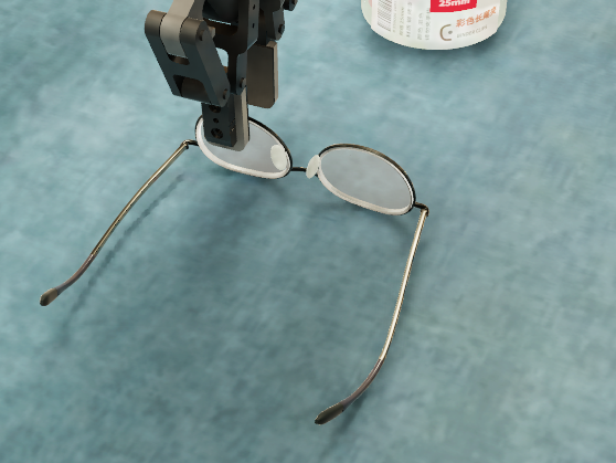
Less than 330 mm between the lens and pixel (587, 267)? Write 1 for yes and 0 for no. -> 0
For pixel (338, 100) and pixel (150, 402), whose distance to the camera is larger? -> pixel (338, 100)
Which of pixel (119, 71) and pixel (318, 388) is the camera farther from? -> pixel (119, 71)
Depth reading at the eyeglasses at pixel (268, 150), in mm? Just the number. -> 658
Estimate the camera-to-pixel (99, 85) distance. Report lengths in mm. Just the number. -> 739
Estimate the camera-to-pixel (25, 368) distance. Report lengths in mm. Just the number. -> 583
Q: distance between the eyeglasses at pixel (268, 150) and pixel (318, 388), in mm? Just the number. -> 143
